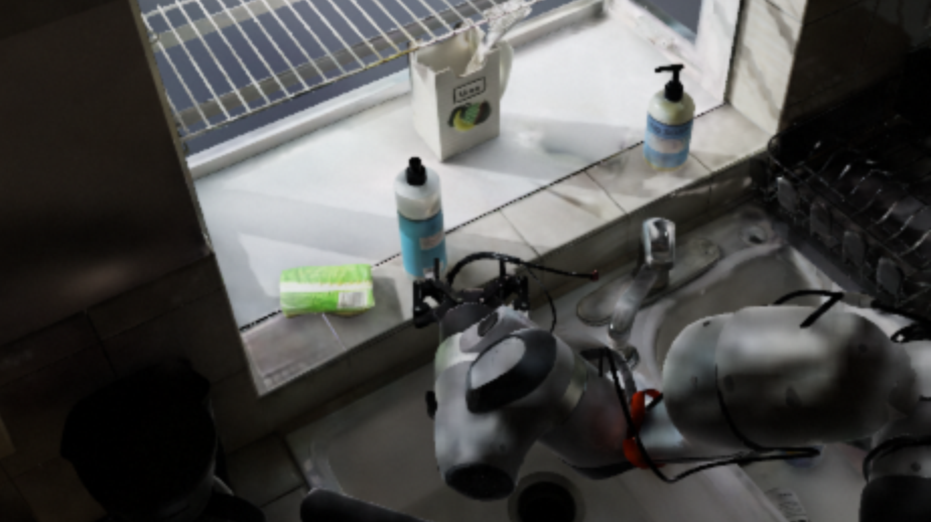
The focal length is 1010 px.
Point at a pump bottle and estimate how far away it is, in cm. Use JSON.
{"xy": [678, 123], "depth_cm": 146.0}
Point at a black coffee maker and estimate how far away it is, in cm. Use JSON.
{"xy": [152, 476], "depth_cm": 103.2}
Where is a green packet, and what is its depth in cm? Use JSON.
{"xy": [343, 289], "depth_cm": 138.7}
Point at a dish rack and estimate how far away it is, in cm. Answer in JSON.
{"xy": [855, 107], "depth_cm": 160.0}
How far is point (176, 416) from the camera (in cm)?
108.4
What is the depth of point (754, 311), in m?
0.80
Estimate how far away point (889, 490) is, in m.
0.69
